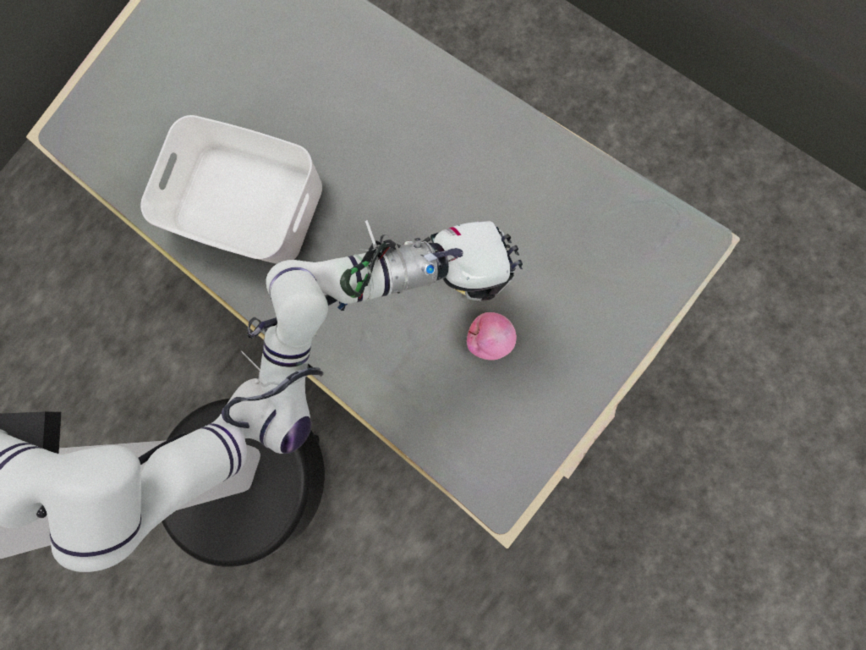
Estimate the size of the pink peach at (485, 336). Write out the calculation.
True size ≈ 7.7 cm
Edges: (467, 336), (515, 336)
Size in pixels = 515 − 467 = 48 px
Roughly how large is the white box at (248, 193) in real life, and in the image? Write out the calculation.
True size ≈ 29.0 cm
Edges: (155, 163), (313, 214)
Size in pixels = √((313 − 155)² + (214 − 163)²) = 166 px
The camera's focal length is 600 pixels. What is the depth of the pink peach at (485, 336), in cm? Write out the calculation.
Distance = focal length × true size ÷ size in pixels = 600 × 7.7 ÷ 48 = 96.2 cm
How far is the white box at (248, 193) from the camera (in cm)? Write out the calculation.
Distance = focal length × true size ÷ size in pixels = 600 × 29.0 ÷ 166 = 104.8 cm
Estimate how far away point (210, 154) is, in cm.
113.6
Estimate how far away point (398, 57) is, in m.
1.11
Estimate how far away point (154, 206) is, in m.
1.07
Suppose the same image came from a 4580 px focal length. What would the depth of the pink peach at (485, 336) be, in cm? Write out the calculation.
Distance = focal length × true size ÷ size in pixels = 4580 × 7.7 ÷ 48 = 734.7 cm
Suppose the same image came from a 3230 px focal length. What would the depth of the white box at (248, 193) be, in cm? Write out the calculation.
Distance = focal length × true size ÷ size in pixels = 3230 × 29.0 ÷ 166 = 564.3 cm
